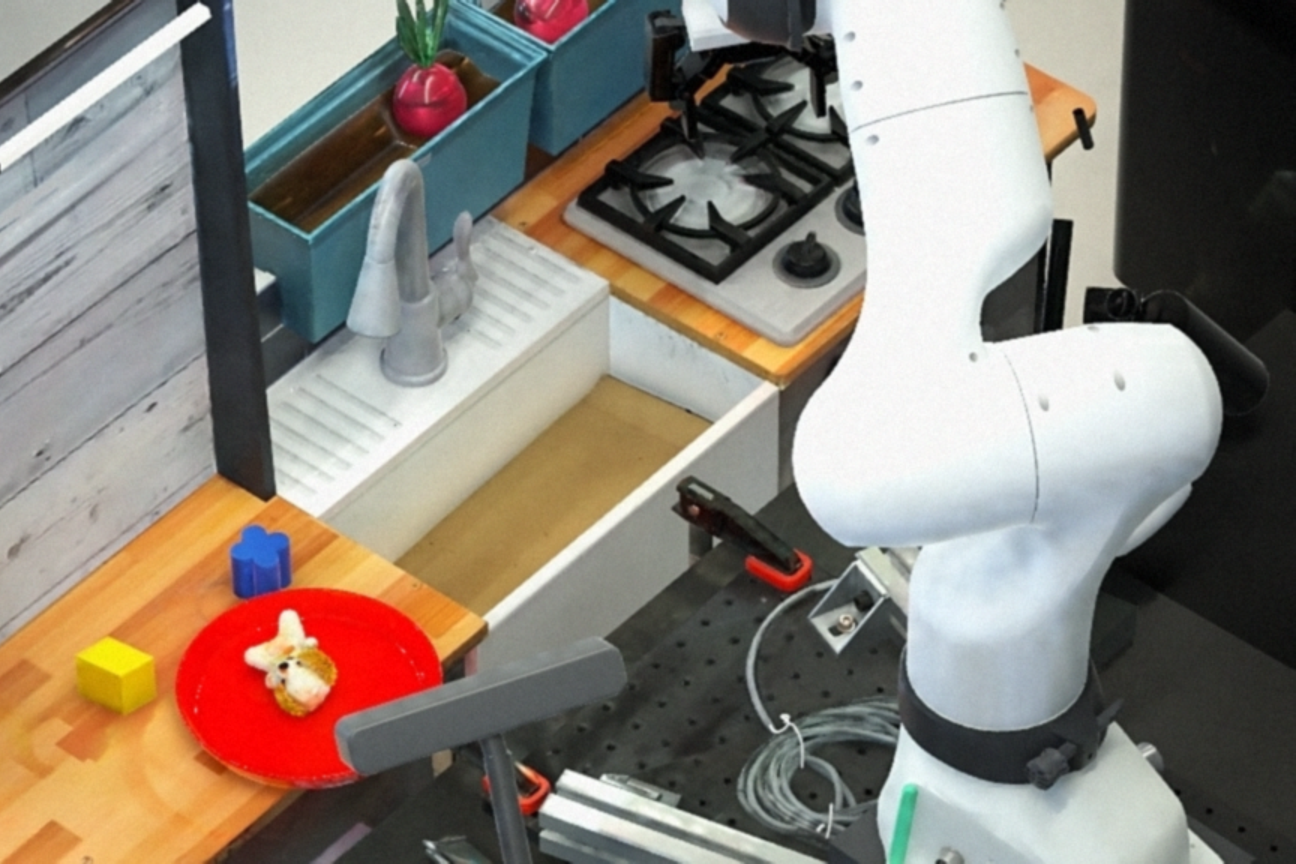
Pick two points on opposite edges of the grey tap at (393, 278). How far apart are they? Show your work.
Physical size ≈ 12.5 cm
Endpoints: (380, 338), (419, 170)
Apparent size = √((419 − 380)² + (338 − 170)²) = 172 px
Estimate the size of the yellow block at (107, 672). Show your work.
Physical size ≈ 6.3 cm
Endpoints: (75, 657), (155, 694)
Apparent size = √((155 − 75)² + (694 − 657)²) = 88 px
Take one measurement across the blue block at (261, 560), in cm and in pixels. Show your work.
Physical size ≈ 4.3 cm
Endpoints: (231, 562), (290, 559)
Apparent size = √((290 − 231)² + (562 − 559)²) = 59 px
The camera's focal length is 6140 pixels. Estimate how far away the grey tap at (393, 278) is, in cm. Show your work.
Distance from the camera = focal length × physical size / apparent size = 6140 × 12.5 / 172 = 446.2 cm
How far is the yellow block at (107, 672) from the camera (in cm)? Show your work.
Distance from the camera = focal length × physical size / apparent size = 6140 × 6.3 / 88 = 439.6 cm
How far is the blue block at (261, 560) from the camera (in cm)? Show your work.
Distance from the camera = focal length × physical size / apparent size = 6140 × 4.3 / 59 = 447.5 cm
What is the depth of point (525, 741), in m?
3.997
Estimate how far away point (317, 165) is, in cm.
438.9
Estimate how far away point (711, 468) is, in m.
4.427
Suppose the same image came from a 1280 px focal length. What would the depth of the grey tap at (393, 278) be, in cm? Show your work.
Distance from the camera = focal length × physical size / apparent size = 1280 × 12.5 / 172 = 93.0 cm
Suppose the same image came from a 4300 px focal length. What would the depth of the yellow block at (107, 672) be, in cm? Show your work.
Distance from the camera = focal length × physical size / apparent size = 4300 × 6.3 / 88 = 307.8 cm
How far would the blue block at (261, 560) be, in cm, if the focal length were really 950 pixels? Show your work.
Distance from the camera = focal length × physical size / apparent size = 950 × 4.3 / 59 = 69.2 cm
